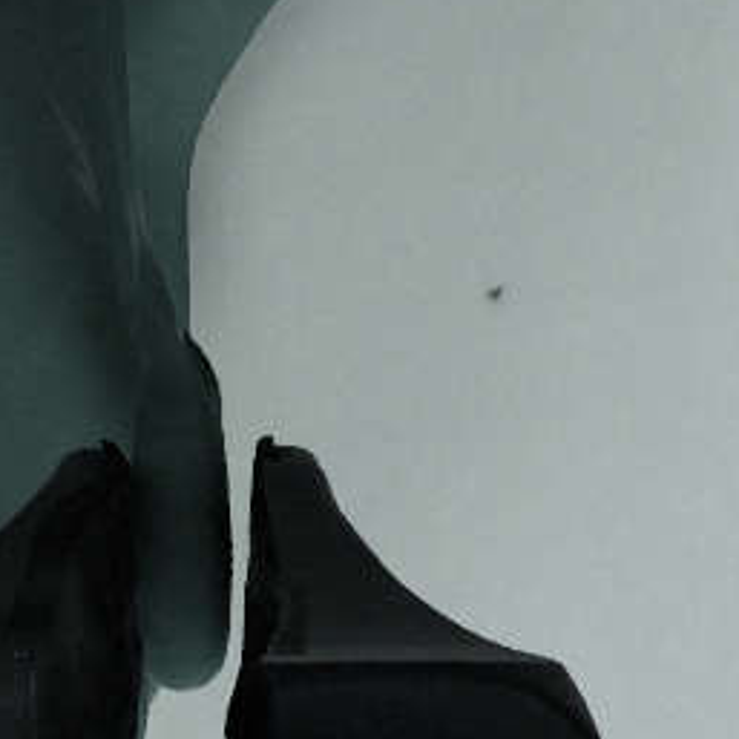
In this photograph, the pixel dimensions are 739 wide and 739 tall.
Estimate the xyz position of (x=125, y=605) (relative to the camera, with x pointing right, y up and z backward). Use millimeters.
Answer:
(-22, -21, -197)

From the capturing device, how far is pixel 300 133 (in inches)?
13.02

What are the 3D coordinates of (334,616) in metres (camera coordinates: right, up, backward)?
(-0.003, -0.019, -0.170)

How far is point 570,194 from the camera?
1.138 feet

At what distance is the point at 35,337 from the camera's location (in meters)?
0.238

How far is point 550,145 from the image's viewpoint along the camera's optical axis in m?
0.343

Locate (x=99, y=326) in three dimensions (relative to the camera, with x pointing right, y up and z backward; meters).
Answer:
(-0.028, 0.004, -0.226)

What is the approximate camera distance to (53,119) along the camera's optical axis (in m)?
0.208

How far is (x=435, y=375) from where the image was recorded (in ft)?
1.146

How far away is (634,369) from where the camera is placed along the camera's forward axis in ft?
1.179

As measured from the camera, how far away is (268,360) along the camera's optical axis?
34.0 cm

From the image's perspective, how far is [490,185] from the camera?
342mm
